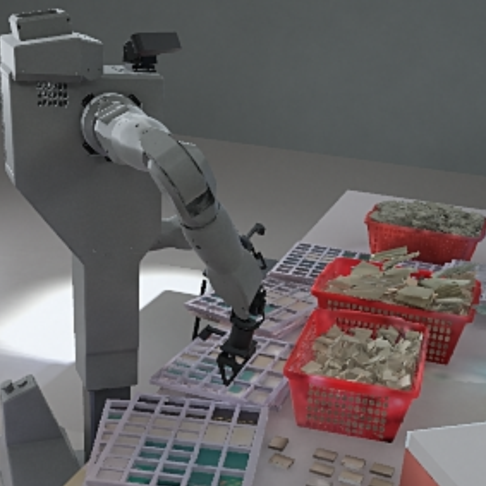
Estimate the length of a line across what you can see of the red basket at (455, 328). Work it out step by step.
Physical size ≈ 47.0 cm
Edges: (314, 296), (467, 323)
Apparent size = √((467 - 314)² + (323 - 296)²) = 155 px
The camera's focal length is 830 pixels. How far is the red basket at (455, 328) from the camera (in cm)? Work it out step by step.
Depth = focal length · physical size / apparent size = 830 · 47.0 / 155 = 251.7 cm
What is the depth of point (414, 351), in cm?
225.9
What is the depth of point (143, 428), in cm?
200.8
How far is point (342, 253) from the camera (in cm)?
344.3
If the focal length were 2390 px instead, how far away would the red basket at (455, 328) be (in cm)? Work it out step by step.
Depth = focal length · physical size / apparent size = 2390 · 47.0 / 155 = 724.7 cm
